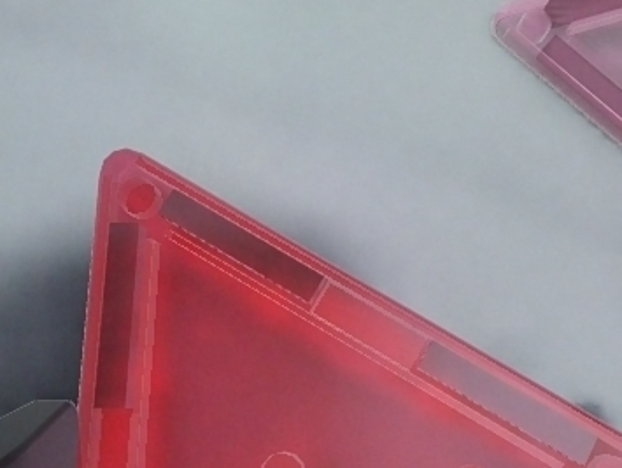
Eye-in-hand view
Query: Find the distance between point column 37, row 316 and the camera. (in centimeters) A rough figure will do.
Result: 12 cm.
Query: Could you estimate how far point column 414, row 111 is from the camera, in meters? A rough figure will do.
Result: 0.13 m.
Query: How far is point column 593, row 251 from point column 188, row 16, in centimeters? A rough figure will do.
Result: 7 cm.
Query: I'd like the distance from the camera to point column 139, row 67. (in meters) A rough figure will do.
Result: 0.13 m.
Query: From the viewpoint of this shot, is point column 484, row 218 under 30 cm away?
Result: Yes.
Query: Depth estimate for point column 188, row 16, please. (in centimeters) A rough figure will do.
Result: 13 cm.
